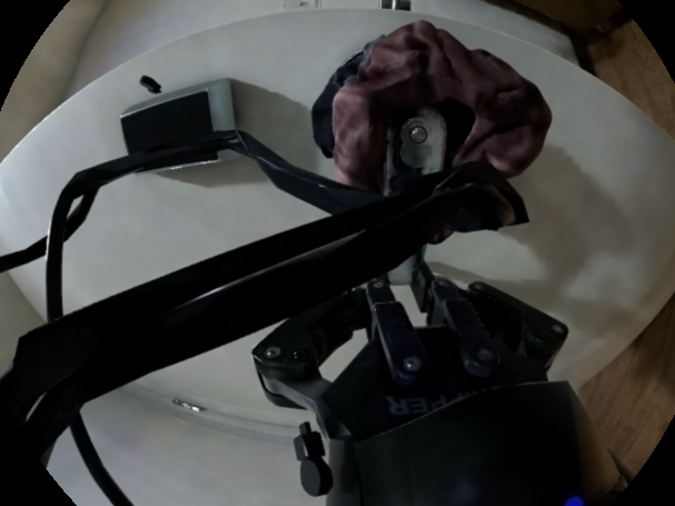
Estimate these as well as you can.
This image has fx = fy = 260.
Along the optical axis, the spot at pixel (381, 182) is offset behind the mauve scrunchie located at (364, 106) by 1.2 inches.
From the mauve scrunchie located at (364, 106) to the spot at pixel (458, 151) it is 1.9 inches.
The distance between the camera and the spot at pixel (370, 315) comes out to 4.8 inches.
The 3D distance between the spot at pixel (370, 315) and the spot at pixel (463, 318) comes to 1.9 inches.
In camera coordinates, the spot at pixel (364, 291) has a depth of 5.1 inches.
